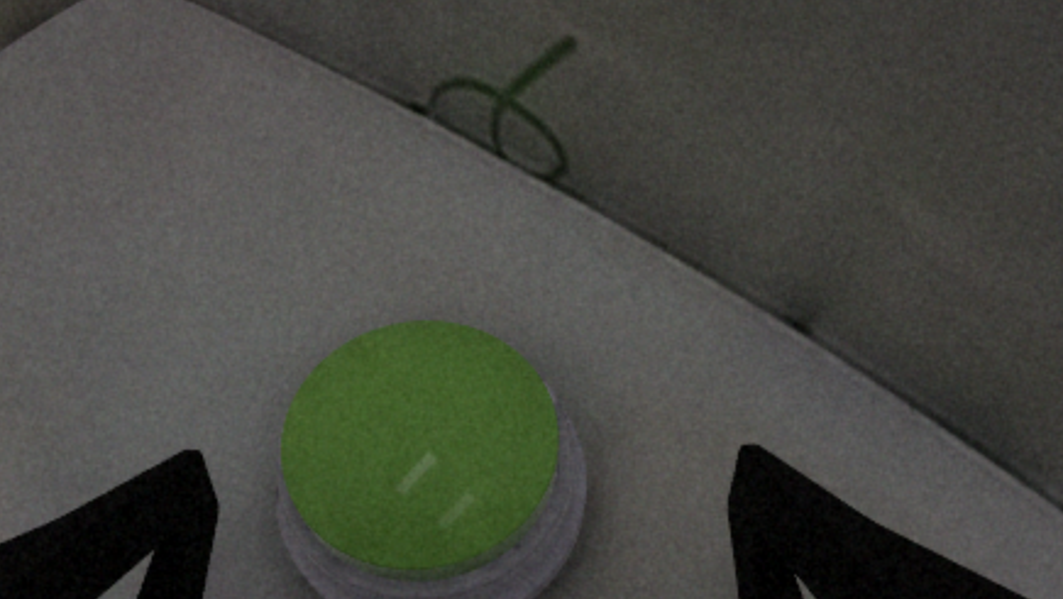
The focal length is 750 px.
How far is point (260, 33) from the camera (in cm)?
36.1
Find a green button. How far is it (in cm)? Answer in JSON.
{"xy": [475, 509], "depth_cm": 16.7}
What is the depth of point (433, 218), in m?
0.273
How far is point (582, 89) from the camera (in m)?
0.241
